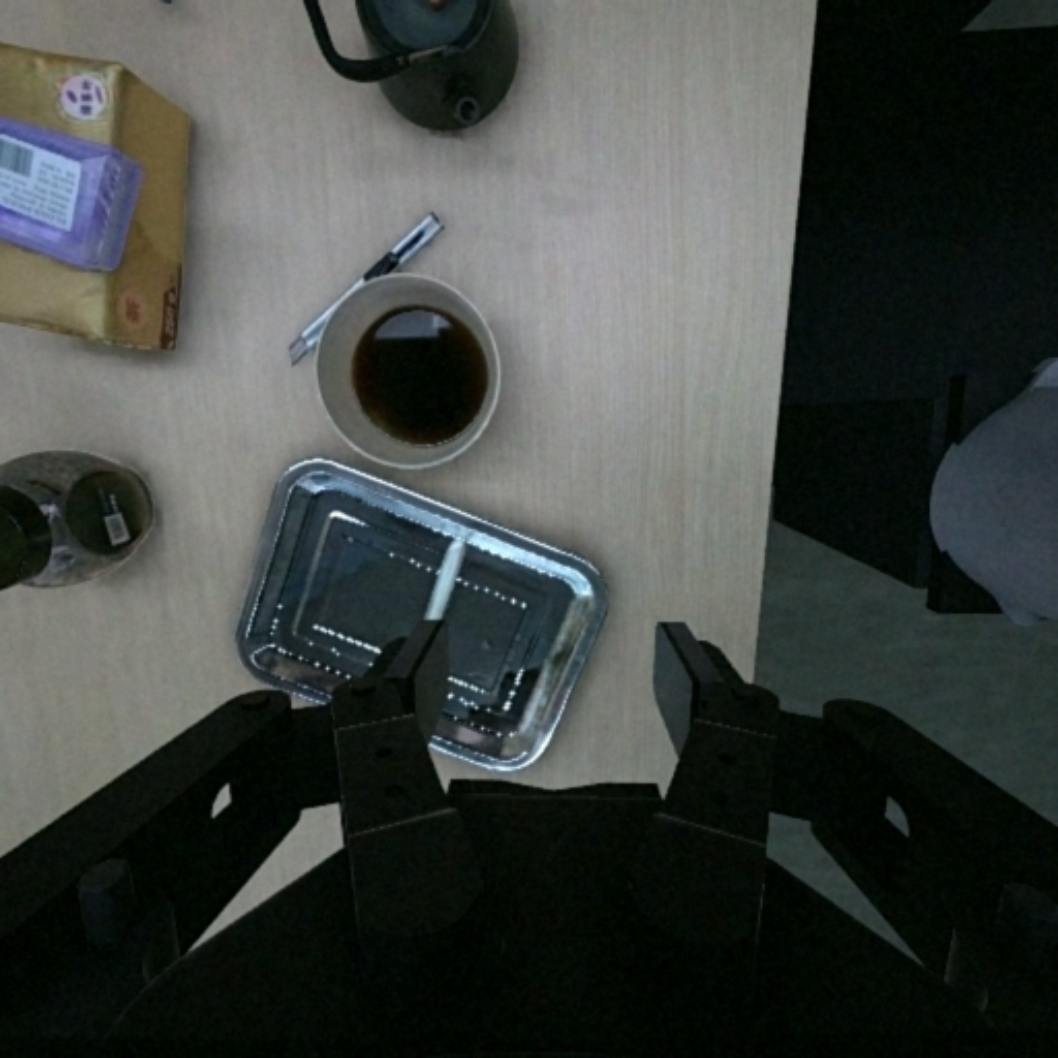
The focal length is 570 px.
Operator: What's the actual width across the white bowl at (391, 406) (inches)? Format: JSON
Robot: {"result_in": 4.7}
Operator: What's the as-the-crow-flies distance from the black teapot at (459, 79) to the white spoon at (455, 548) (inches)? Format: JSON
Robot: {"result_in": 11.8}
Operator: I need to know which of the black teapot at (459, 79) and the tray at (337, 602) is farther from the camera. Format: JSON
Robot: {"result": "tray"}
